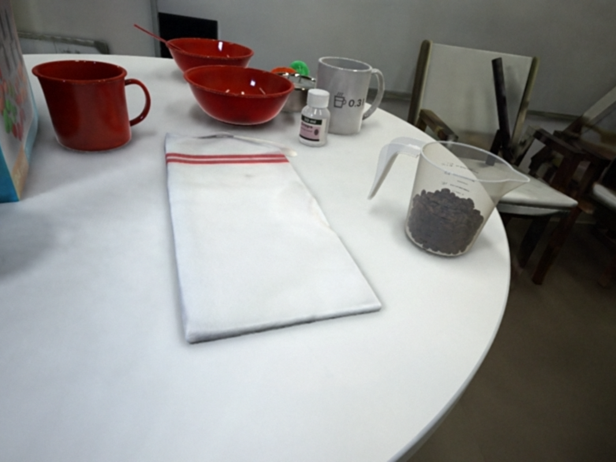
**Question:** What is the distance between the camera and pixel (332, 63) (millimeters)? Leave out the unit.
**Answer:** 601

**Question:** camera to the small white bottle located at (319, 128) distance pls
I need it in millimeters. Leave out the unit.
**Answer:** 528

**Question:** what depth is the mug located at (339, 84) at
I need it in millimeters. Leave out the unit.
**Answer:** 549

